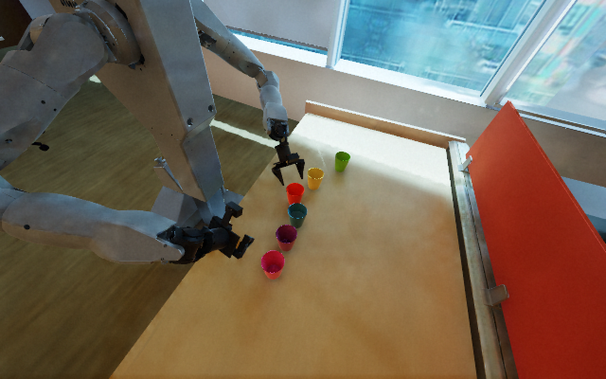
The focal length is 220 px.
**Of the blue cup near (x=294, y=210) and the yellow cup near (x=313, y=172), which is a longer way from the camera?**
the yellow cup

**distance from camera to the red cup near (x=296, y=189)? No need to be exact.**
98 cm

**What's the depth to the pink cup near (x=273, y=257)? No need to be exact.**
76 cm

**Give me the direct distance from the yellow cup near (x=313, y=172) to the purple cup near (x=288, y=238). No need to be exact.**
35 cm

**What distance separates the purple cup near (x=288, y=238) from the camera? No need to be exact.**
86 cm

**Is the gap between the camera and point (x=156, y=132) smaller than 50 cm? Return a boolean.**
false

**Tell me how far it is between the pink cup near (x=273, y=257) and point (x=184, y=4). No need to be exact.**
84 cm

